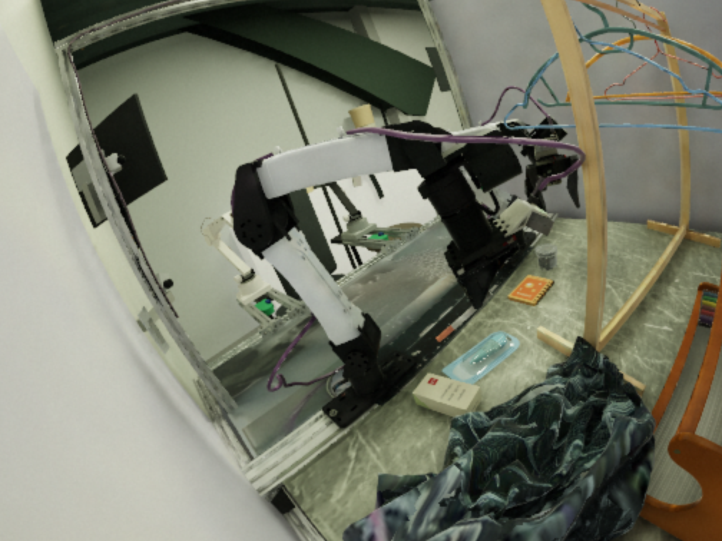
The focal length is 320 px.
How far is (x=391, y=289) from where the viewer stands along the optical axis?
0.943 metres

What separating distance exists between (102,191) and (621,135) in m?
1.310

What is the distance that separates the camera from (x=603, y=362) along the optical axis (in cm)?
35.4

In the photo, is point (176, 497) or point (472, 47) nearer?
point (176, 497)

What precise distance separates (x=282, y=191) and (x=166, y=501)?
1.248ft

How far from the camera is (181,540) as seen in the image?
0.139 m

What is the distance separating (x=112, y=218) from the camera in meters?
0.476

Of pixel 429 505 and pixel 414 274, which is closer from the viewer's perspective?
pixel 429 505

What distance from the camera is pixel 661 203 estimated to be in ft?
2.156

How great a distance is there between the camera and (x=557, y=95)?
76.2cm

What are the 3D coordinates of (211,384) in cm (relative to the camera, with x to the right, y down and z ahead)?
(-33.6, 25.6, 63.5)

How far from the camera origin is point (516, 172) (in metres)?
0.353

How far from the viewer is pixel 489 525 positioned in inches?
9.10

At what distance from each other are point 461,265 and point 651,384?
386 millimetres

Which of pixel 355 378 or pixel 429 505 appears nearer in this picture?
pixel 429 505

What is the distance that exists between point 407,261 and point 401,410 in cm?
63.7

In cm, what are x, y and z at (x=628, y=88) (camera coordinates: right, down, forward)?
(75.6, -51.6, 57.4)
